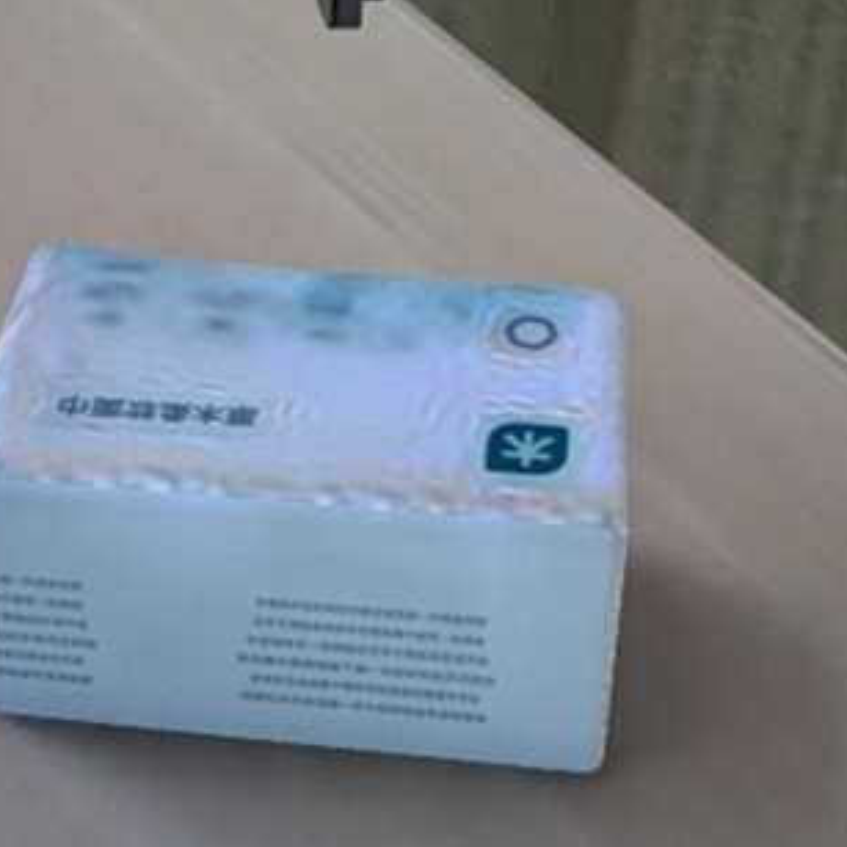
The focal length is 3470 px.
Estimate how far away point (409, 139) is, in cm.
102.5
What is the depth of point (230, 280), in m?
0.829
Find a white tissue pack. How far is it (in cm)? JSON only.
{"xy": [128, 553], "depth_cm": 77.8}
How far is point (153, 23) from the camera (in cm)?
105.6
